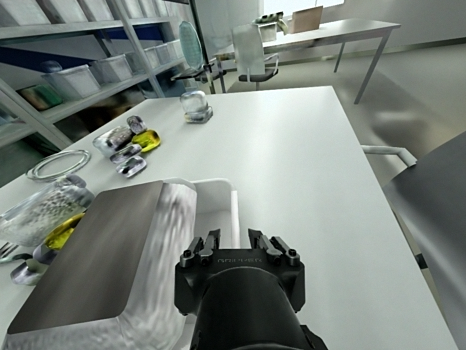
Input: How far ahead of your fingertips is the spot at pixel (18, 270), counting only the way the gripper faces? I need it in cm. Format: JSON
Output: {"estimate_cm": 5.6}
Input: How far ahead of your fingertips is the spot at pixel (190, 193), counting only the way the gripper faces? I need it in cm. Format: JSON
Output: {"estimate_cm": 1.7}
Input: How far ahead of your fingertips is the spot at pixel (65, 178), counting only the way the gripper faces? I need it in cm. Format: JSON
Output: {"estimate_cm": 14.0}
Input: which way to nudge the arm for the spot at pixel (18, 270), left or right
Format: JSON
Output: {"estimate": "left"}
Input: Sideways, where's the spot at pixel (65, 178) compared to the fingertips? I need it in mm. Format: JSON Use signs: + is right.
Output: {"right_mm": -408}
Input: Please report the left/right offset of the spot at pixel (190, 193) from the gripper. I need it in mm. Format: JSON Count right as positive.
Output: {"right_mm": -71}
